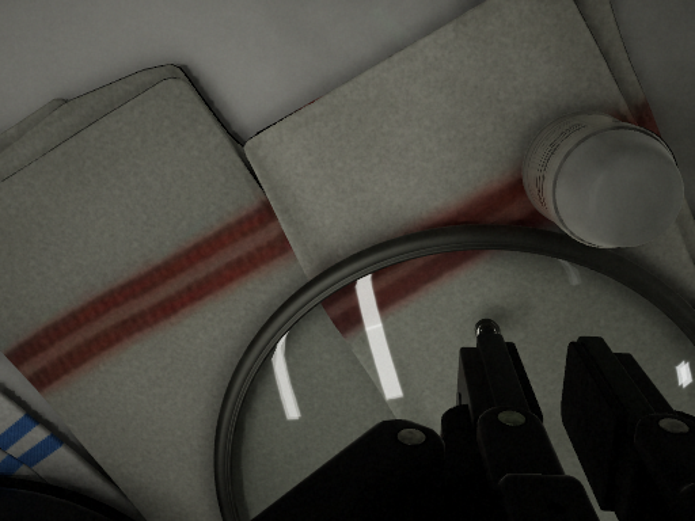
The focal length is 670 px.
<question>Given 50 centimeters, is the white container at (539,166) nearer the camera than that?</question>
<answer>yes</answer>
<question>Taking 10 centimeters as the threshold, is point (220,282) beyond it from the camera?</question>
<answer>yes</answer>
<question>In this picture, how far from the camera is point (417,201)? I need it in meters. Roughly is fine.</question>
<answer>0.29</answer>
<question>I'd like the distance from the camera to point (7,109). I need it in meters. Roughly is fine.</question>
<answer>0.29</answer>
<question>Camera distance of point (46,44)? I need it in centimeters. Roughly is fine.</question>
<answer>28</answer>
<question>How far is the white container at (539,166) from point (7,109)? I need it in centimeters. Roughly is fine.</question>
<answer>23</answer>
